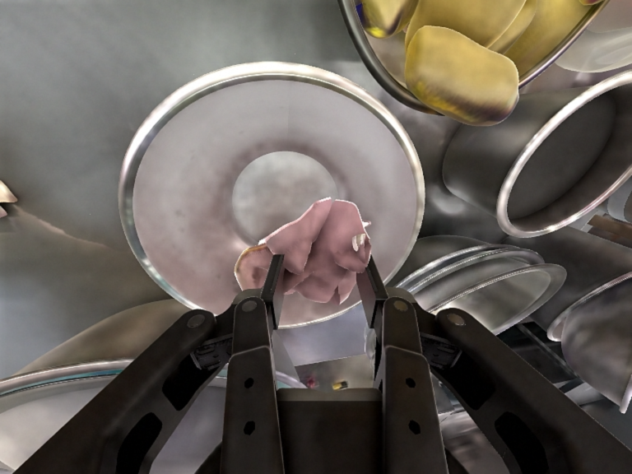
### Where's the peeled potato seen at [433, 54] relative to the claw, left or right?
Right.

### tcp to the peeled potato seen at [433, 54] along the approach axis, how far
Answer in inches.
~1.2 inches.

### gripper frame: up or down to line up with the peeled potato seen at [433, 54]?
Up.

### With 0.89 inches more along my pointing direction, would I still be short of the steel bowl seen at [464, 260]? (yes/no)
Yes.

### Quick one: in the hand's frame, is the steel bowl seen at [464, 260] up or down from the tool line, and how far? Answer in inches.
Down 1.2 inches.

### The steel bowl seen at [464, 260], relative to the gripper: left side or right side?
Right.

